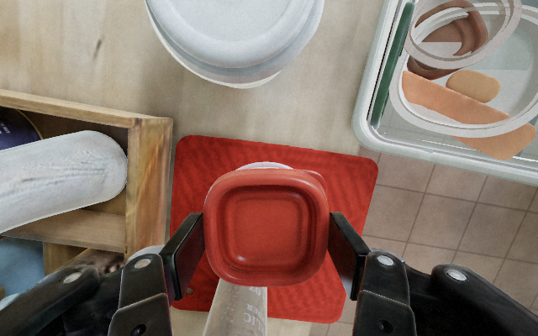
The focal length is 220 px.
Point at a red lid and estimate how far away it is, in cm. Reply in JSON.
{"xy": [273, 245], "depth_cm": 12.1}
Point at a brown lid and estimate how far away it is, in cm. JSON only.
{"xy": [469, 35], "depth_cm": 20.8}
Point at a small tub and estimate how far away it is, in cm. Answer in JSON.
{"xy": [445, 52], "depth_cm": 21.7}
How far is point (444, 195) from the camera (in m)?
1.168
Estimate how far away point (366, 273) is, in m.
0.067
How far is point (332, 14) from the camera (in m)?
0.175
